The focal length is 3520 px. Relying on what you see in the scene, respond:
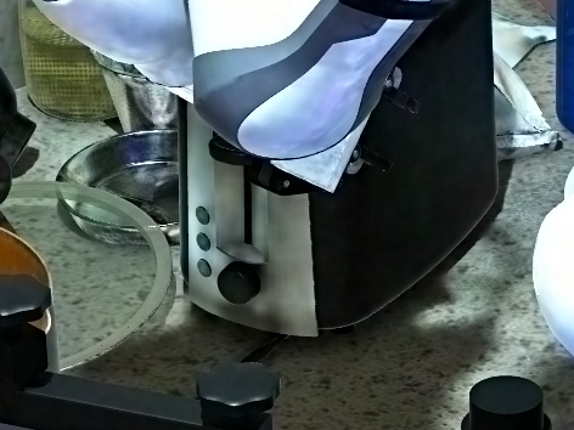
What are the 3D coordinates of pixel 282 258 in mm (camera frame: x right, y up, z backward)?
(-3, -28, -2322)

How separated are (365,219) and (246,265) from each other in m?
0.09

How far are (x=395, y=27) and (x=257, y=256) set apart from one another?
522 mm

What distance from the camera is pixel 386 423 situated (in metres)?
2.27

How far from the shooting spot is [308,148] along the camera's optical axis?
1905 millimetres

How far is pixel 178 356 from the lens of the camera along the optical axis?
7.704 ft

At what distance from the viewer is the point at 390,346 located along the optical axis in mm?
2350

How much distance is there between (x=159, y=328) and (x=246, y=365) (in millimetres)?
876

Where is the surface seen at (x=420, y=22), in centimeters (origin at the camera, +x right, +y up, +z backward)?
(6.9, 10.0, -183.7)

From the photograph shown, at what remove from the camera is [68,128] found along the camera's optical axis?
263.1 cm

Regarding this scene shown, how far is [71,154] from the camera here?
259.5cm

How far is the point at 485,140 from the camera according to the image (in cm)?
244.0

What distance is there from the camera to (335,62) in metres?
1.85

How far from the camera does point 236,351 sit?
2.35m

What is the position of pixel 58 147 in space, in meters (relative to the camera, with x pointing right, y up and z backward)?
(-0.169, 0.050, -2.606)
